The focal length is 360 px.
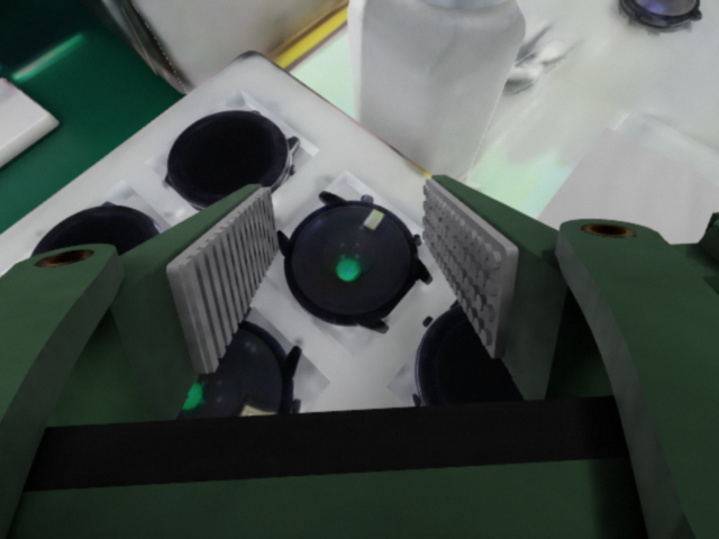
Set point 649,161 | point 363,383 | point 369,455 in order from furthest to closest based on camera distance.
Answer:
point 649,161
point 363,383
point 369,455

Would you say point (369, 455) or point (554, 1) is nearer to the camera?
point (369, 455)

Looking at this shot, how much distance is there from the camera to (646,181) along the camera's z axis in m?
0.200

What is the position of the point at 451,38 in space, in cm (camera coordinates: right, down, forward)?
(3.0, -7.7, 12.0)

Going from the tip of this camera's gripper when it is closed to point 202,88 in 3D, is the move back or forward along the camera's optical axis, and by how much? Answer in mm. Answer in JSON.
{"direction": "forward", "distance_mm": 42}

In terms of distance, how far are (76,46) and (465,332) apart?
0.328 meters

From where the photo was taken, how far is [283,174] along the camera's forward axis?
147 mm

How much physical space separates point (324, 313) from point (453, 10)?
0.367ft

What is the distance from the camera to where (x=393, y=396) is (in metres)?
0.117

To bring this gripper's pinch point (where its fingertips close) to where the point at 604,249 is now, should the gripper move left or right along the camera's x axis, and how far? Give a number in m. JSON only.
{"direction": "right", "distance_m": 0.031}

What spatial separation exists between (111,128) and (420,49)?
20.9 cm

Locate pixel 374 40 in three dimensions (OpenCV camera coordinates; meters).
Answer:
(0.006, -0.084, 0.132)

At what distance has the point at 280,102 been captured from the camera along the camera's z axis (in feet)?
0.530

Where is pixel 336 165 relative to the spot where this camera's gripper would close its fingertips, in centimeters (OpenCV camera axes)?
(-0.6, -2.4, 2.6)

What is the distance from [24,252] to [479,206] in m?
0.163

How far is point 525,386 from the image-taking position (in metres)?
0.057

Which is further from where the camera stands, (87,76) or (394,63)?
(87,76)

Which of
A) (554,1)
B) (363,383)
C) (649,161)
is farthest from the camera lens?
(554,1)

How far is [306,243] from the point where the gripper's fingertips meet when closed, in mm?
21

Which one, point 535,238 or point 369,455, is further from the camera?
point 535,238

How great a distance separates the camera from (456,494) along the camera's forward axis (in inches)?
0.79

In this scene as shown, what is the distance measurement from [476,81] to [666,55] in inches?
8.39

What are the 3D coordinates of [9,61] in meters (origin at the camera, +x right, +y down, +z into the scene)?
(-0.245, -0.146, 0.254)

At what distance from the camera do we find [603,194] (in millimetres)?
197

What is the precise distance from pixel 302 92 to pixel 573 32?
21.7cm

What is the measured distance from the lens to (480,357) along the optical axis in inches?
4.61

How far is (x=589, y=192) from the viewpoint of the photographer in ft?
0.648
